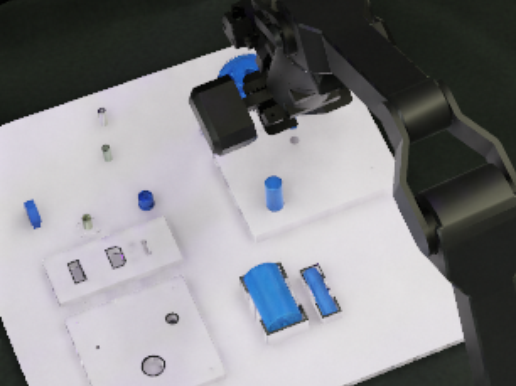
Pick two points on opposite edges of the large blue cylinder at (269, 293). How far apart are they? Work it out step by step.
True size ≈ 6.0 cm
Edge pixels: (256, 266), (285, 325)
Size in the image = sqrt((285 - 256)^2 + (325 - 266)^2) = 66 px
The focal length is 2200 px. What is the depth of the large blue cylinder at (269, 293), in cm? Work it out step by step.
Depth = focal length * true size / size in the image = 2200 * 6.0 / 66 = 200.0 cm
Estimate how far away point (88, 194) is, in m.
2.023
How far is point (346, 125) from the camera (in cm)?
206.5
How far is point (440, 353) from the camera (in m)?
1.959
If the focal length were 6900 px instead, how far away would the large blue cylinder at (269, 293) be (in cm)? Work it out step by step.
Depth = focal length * true size / size in the image = 6900 * 6.0 / 66 = 627.3 cm
